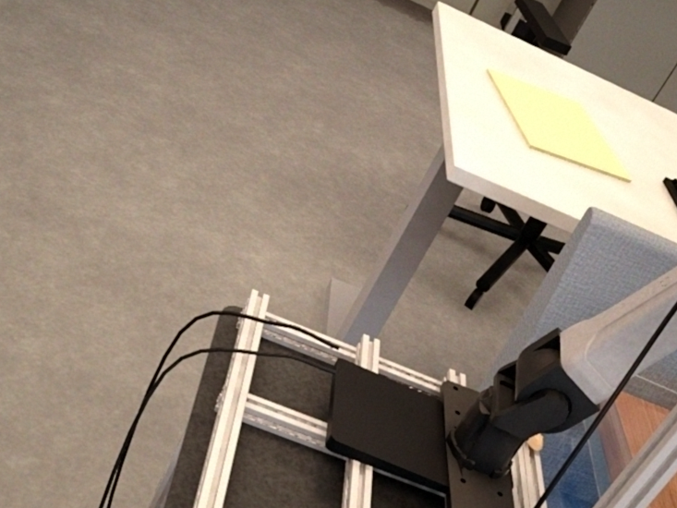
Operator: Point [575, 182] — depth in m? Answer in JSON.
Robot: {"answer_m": 1.70}
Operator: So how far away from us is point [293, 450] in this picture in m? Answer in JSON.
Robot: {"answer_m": 1.01}
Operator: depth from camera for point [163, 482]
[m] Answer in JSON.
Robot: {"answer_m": 1.25}
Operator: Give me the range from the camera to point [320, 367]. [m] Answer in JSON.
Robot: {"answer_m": 0.98}
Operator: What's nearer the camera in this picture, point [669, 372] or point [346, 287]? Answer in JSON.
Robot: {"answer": "point [669, 372]"}
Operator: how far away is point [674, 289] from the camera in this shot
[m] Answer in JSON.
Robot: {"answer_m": 0.90}
